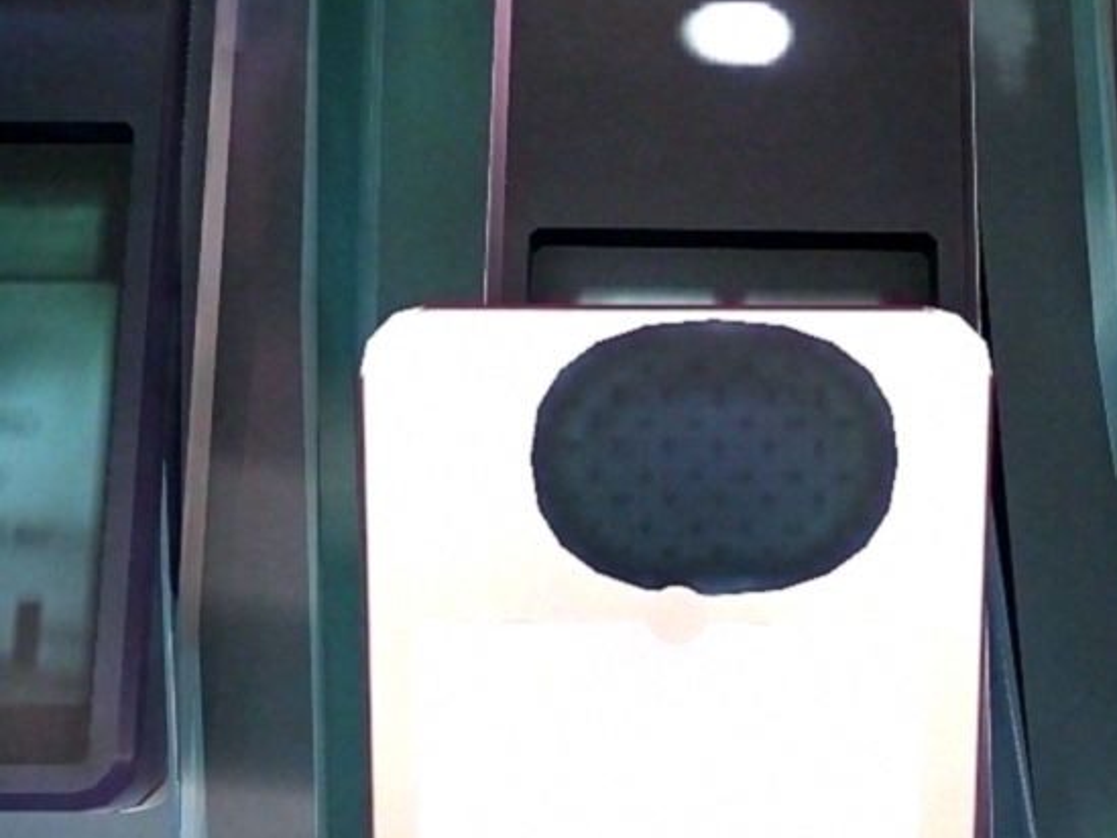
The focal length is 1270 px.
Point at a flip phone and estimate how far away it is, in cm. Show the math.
Pixel: (615, 592)
Edges: (368, 773), (980, 773)
Size in pixels = 980 - 368 = 612 px
Physical size ≈ 5.2 cm
Depth = focal length * physical size / size in pixels = 1270 * 5.2 / 612 = 10.8 cm
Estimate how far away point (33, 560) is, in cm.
13.4
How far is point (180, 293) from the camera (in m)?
0.137
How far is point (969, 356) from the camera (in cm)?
10.4
